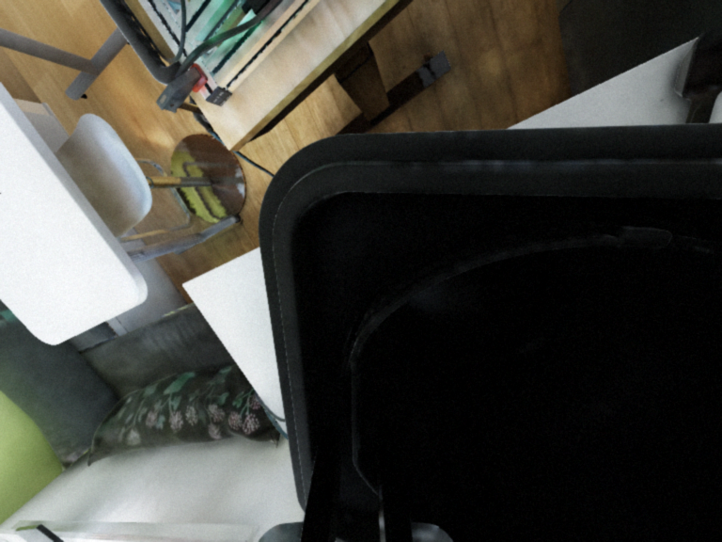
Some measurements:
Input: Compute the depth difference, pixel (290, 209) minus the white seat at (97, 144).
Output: approximately -796 millimetres
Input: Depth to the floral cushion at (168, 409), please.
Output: approximately 1059 millimetres
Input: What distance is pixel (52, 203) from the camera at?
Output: approximately 748 millimetres
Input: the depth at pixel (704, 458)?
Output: approximately 86 millimetres
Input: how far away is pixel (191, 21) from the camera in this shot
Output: approximately 418 millimetres
